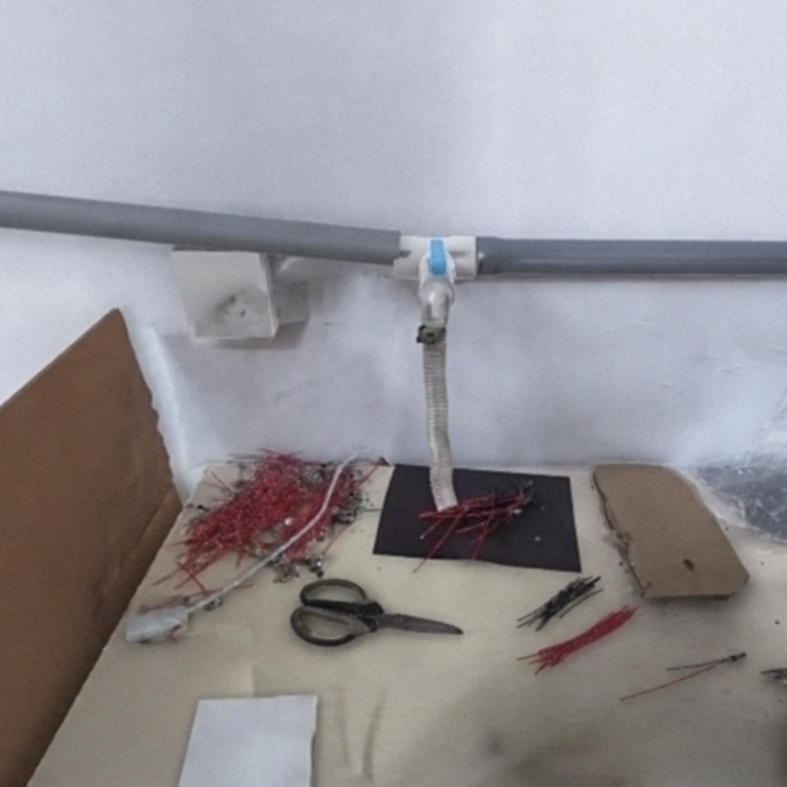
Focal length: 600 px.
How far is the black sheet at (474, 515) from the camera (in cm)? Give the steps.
True size: about 20.5 cm
Edges: (384, 508), (574, 524)
Apparent size = sqrt((574 - 384)^2 + (524 - 508)^2) = 191 px
Distance = focal length * true size / apparent size = 600 * 20.5 / 191 = 64.4 cm
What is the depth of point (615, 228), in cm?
56.2
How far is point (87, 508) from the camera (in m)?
0.533
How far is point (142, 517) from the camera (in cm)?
62.6
